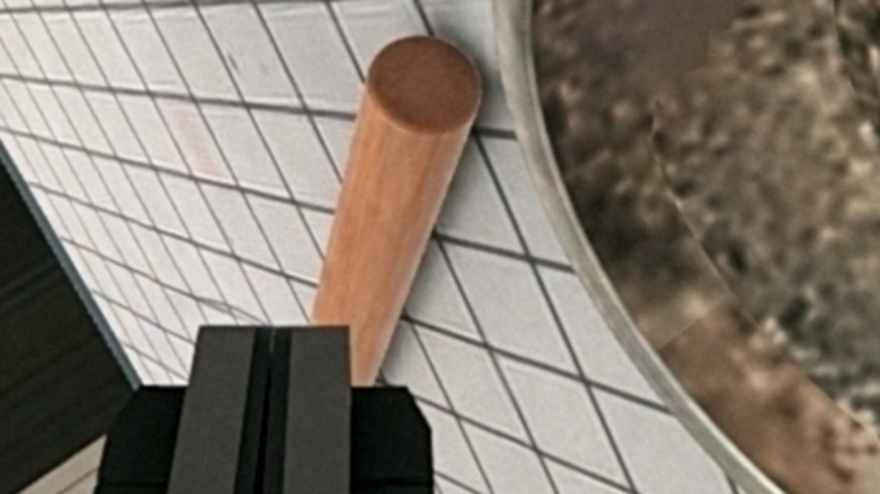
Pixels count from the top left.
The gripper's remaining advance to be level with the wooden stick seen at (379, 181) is 185 millimeters.
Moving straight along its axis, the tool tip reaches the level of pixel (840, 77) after 97 millimeters.
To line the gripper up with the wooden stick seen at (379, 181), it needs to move 7 millimeters right.
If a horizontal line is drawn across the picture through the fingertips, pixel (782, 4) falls above it.
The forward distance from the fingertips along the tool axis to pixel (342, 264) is 211 millimeters.
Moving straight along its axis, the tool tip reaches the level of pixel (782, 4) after 100 millimeters.
